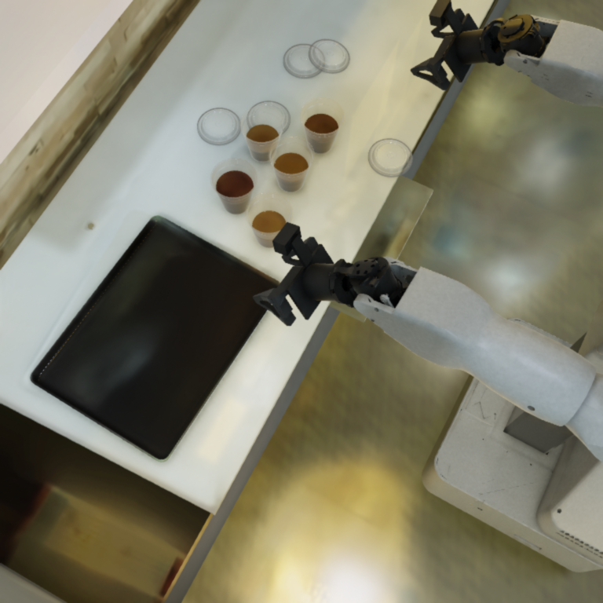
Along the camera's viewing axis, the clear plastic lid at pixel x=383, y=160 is five feet out.
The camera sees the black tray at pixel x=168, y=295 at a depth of five feet.
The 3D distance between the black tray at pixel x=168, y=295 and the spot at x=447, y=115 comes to five feet.
